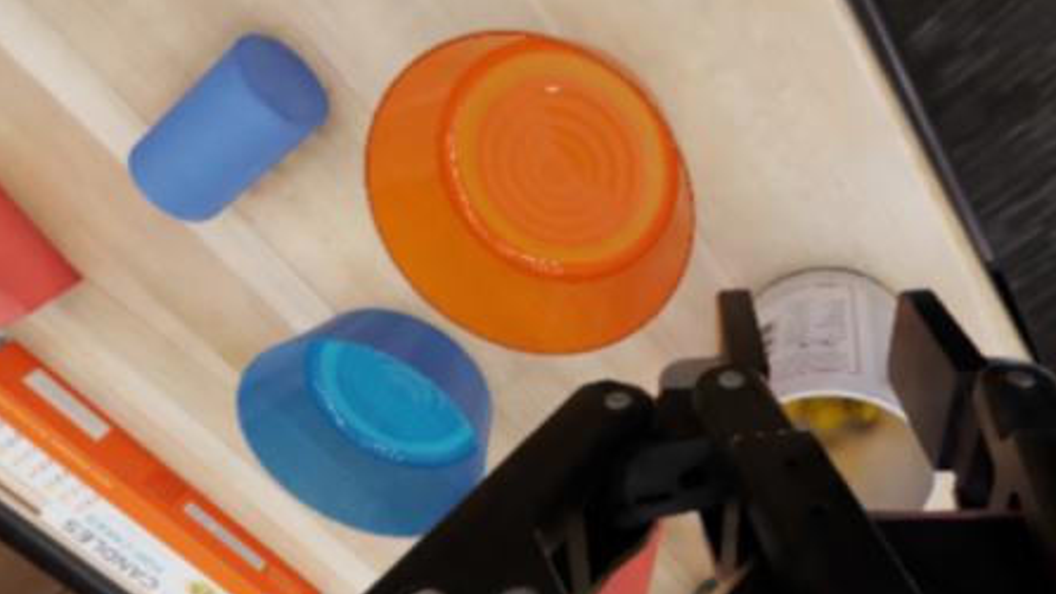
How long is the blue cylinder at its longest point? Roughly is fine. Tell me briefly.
3 in or so.
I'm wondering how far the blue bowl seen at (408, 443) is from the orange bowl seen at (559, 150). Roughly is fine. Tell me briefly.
Around 8 in, point to point.
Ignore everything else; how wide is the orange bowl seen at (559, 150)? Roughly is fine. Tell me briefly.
Around 5 in across.
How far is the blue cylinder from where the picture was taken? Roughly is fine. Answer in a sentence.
Its depth is about 11 in.
